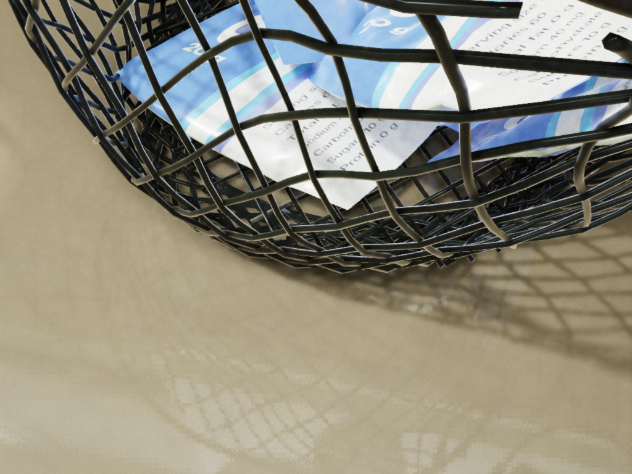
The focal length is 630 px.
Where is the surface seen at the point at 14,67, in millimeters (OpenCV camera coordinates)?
(-76, -43, 158)

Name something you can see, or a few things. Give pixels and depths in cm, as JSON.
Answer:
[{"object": "black wire basket", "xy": [513, 226], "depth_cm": 13.6}]

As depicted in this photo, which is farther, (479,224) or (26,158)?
(26,158)

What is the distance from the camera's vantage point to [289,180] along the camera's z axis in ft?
0.281

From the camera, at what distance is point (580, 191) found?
7.1cm

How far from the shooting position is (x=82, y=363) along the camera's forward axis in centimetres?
12.4

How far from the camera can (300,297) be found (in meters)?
0.135

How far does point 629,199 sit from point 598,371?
62 mm

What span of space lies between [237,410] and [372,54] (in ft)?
0.290

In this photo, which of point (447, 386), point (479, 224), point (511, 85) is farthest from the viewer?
point (447, 386)

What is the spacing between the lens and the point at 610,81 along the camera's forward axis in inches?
4.94

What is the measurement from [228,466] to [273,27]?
0.092 meters

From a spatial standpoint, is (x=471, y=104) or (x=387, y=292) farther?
(x=387, y=292)

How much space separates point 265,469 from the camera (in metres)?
0.117

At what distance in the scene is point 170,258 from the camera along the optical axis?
0.448 ft

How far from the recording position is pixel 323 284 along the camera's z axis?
0.137 metres

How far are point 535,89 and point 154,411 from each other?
0.091m

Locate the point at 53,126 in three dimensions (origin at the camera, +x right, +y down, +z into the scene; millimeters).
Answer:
(-63, -26, 150)
